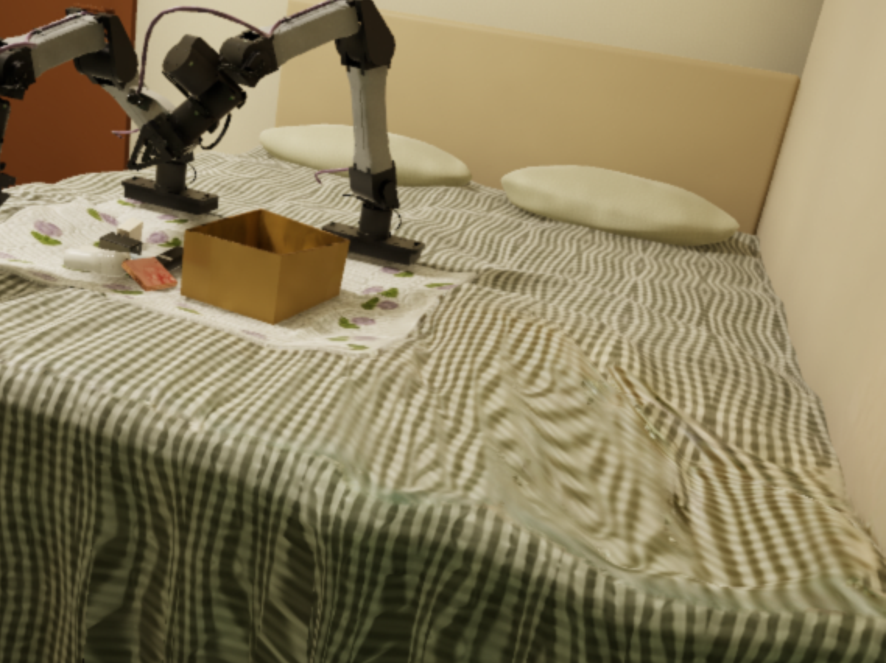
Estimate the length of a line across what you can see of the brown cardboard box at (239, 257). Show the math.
Actual size ≈ 28.5 cm
Opposite edges: (183, 239), (339, 289)
Size in pixels = √((339 − 183)² + (289 − 239)²) = 164 px
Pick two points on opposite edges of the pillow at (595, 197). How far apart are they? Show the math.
Actual size ≈ 62.8 cm
Opposite edges: (503, 176), (736, 230)
Size in pixels = √((736 − 503)² + (230 − 176)²) = 239 px
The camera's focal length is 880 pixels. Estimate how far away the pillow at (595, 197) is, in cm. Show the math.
Distance from the camera = focal length × actual size / size in pixels = 880 × 62.8 / 239 = 231.2 cm
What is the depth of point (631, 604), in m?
0.83
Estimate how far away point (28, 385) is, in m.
1.03
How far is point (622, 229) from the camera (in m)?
2.25
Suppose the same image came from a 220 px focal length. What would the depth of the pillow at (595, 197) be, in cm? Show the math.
Distance from the camera = focal length × actual size / size in pixels = 220 × 62.8 / 239 = 57.8 cm
